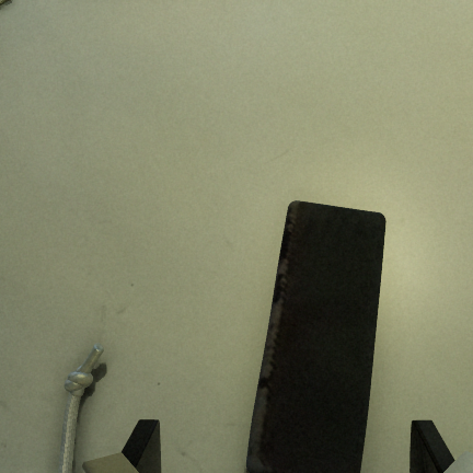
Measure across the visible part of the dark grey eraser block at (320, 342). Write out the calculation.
Physical size ≈ 4.9 cm
Edges: (266, 335), (374, 349)
Apparent size = sqrt((374 - 266)^2 + (349 - 335)^2) = 109 px
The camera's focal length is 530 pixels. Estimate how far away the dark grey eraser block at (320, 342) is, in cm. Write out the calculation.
Depth = focal length * physical size / apparent size = 530 * 4.9 / 109 = 23.8 cm
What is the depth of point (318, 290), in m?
0.246
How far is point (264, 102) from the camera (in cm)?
32.0
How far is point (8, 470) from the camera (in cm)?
24.8
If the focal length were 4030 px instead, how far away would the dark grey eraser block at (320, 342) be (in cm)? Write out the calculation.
Depth = focal length * physical size / apparent size = 4030 * 4.9 / 109 = 181.2 cm
